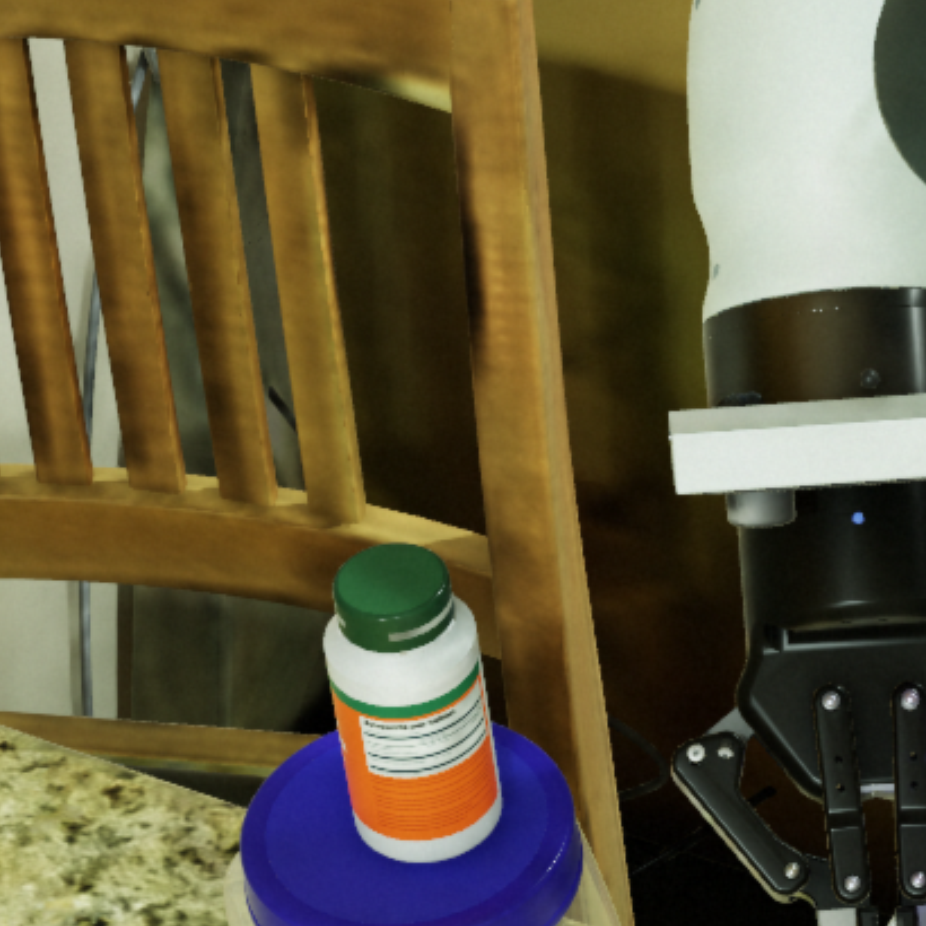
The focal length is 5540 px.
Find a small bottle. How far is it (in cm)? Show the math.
Location: (437, 771)
Opposite edges: (341, 745), (489, 720)
Size in the image = √((489 − 341)² + (745 − 720)²) = 150 px
Real size ≈ 5.0 cm
Distance from the camera = focal length × real size / size in the image = 5540 × 5.0 / 150 = 184.7 cm
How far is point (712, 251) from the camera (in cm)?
177.0
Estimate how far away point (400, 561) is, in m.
1.799
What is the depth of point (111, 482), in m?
2.652
